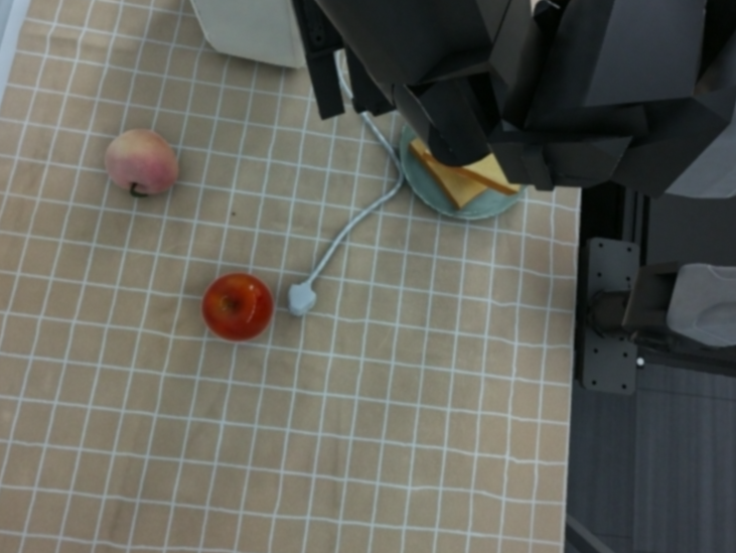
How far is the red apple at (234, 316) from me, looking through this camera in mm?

405

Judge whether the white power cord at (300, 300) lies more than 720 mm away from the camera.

no

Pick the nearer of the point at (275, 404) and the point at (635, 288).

point at (635, 288)

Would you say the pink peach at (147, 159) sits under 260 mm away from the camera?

no

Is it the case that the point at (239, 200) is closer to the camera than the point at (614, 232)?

yes

